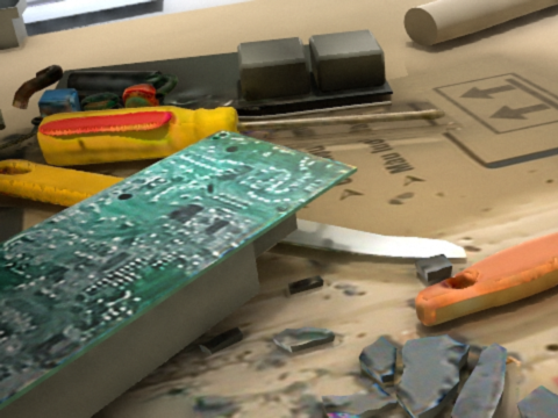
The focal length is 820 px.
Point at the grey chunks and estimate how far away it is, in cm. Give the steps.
Pixel: (419, 400)
Endpoints: (403, 371), (459, 381)
Apparent size = sqrt((459 - 403)**2 + (381 - 371)**2) = 57 px
Actual size ~ 1.6 cm
Depth = focal length * actual size / apparent size = 820 * 1.6 / 57 = 23.0 cm
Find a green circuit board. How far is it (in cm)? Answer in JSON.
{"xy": [73, 350], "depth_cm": 21.9}
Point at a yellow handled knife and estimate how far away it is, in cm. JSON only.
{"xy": [398, 246], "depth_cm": 30.9}
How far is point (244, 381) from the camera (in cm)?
24.9
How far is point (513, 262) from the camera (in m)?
0.277
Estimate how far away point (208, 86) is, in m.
0.480
